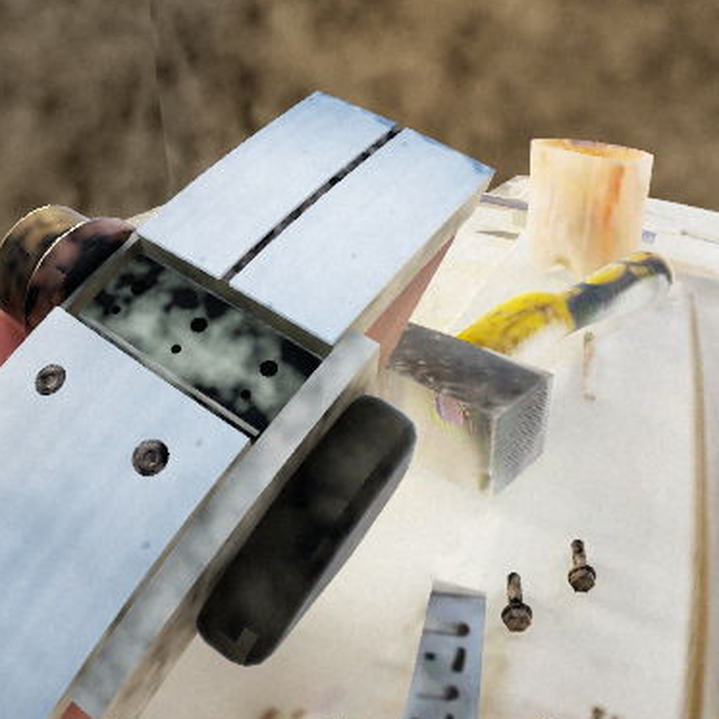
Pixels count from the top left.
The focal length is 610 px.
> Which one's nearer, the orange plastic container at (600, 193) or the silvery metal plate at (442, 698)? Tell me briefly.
Looks like the silvery metal plate.
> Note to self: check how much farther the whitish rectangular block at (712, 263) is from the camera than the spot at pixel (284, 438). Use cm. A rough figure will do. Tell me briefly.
Approximately 32 cm.
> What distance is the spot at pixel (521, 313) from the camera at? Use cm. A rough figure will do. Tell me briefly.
30 cm or so.
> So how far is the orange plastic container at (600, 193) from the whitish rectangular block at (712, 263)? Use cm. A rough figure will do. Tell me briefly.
14 cm
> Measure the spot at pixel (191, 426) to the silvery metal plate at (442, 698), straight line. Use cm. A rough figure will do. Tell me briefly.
Close to 11 cm.
